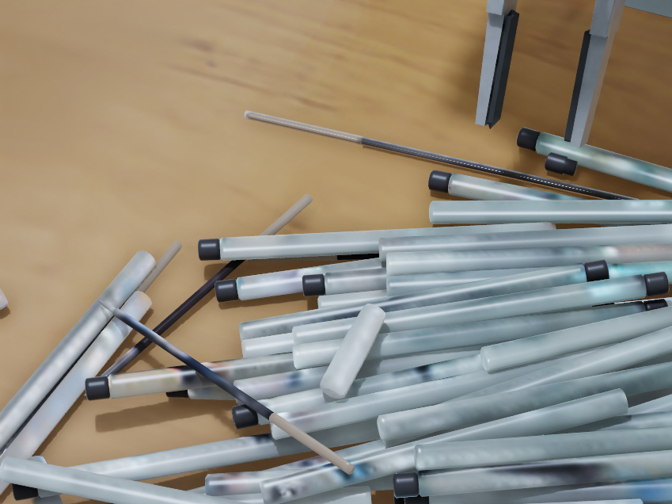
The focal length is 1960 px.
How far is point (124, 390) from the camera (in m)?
0.744
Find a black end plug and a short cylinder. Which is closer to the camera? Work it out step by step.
Black end plug: pixel (559, 160), depth ≈ 82.3 cm
Short cylinder: pixel (354, 339), depth ≈ 73.4 cm
Comparison: 73.4 < 82.3
Answer: short cylinder
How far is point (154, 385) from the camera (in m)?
0.746
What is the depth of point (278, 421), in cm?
71.9
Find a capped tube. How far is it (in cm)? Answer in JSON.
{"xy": [132, 384], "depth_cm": 74.4}
